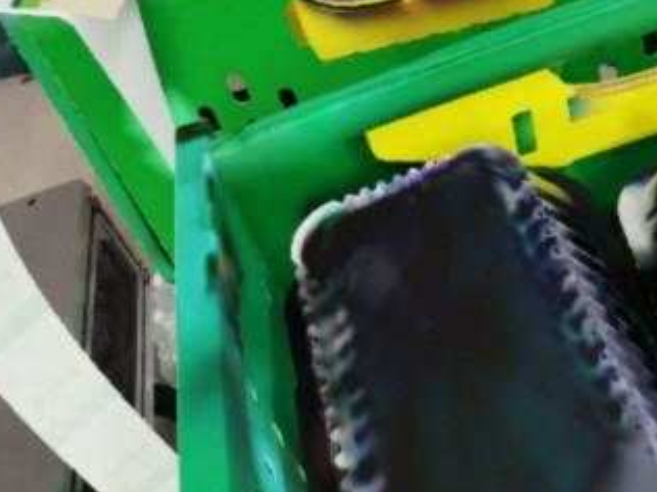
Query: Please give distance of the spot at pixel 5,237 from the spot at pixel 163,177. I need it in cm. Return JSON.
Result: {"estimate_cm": 13.5}
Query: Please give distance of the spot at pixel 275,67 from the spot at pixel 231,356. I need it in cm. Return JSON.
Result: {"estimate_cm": 23.2}
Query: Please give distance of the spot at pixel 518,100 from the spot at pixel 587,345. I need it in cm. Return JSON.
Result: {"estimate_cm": 12.0}
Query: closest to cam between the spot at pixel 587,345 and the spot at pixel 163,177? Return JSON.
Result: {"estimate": "spot at pixel 587,345"}
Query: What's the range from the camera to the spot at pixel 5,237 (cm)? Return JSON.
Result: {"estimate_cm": 58.5}
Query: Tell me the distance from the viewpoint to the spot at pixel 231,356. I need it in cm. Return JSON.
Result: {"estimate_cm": 26.3}
